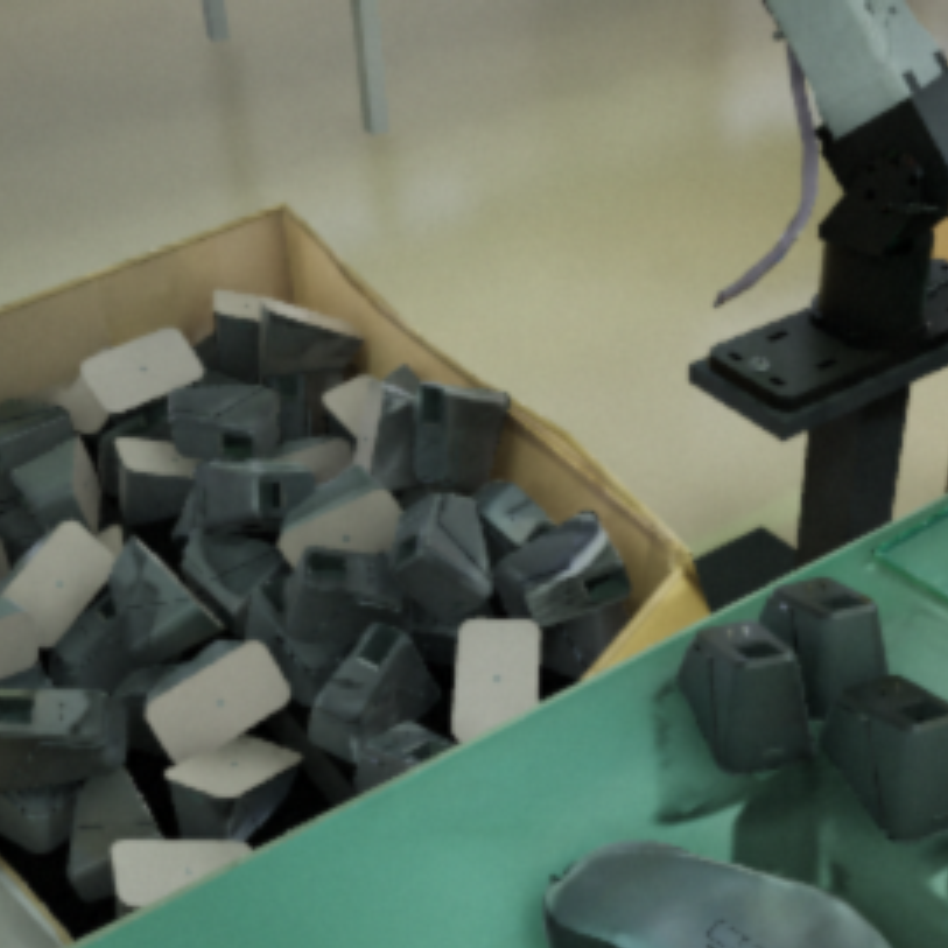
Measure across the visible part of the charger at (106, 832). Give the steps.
True size ≈ 4.1 cm
Edge pixels: (70, 853), (147, 811)
Size in pixels = √((147 - 70)² + (853 - 811)²) = 88 px
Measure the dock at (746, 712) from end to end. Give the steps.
True size ≈ 6.4 cm
Edge pixels: (725, 622), (760, 772)
Size in pixels = √((760 - 725)² + (772 - 622)²) = 154 px
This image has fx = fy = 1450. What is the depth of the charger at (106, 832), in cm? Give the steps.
Depth = focal length × true size / size in pixels = 1450 × 4.1 / 88 = 67.6 cm
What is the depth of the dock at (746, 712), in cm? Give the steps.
Depth = focal length × true size / size in pixels = 1450 × 6.4 / 154 = 60.3 cm
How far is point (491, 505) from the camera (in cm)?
79.4
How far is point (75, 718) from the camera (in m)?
0.708
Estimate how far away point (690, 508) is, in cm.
195.3
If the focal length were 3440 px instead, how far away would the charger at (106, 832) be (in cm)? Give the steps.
Depth = focal length × true size / size in pixels = 3440 × 4.1 / 88 = 160.3 cm
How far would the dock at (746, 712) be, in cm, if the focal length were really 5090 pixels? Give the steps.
Depth = focal length × true size / size in pixels = 5090 × 6.4 / 154 = 211.5 cm
